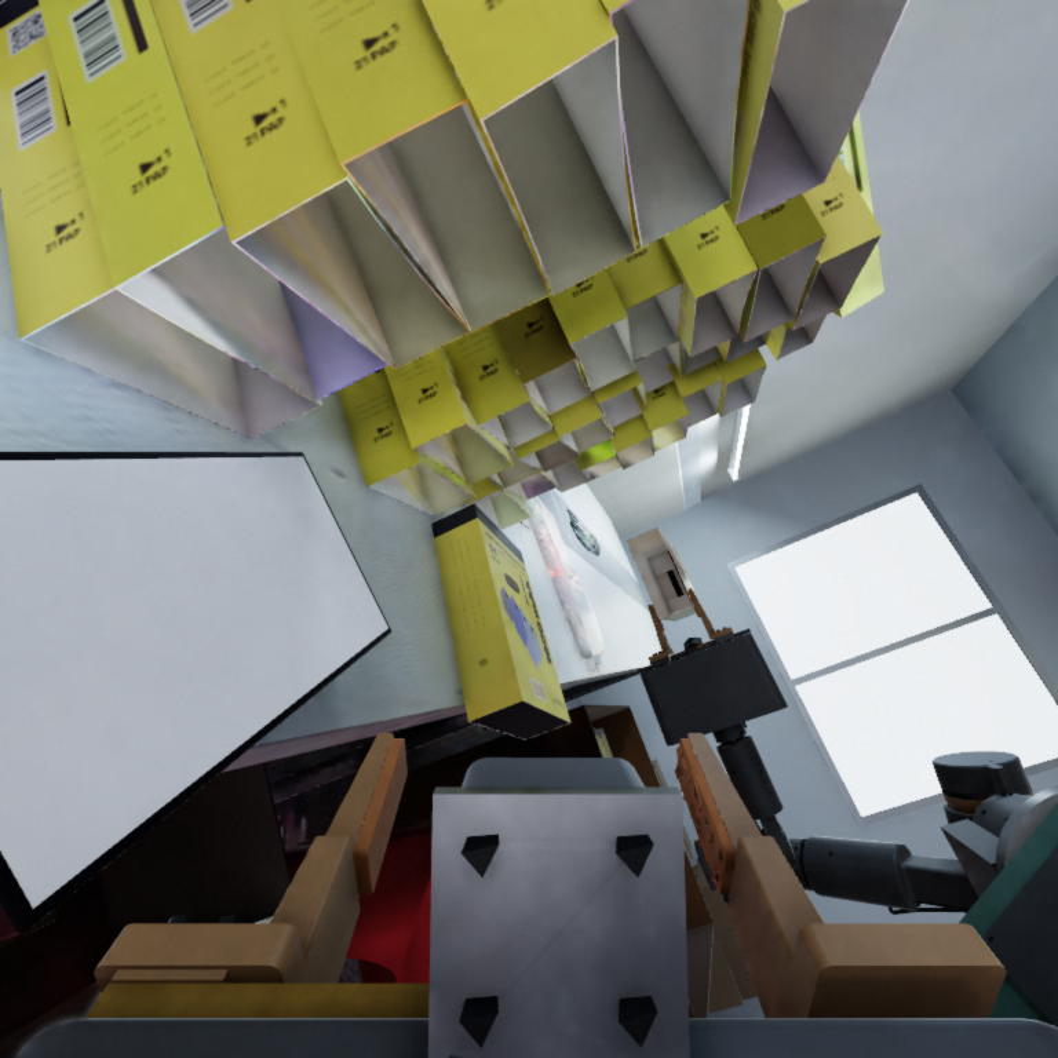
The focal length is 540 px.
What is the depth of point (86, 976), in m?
0.696
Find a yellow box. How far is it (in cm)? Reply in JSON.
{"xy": [500, 626], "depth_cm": 41.4}
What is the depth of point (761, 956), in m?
0.097
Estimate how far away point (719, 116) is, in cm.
21.5
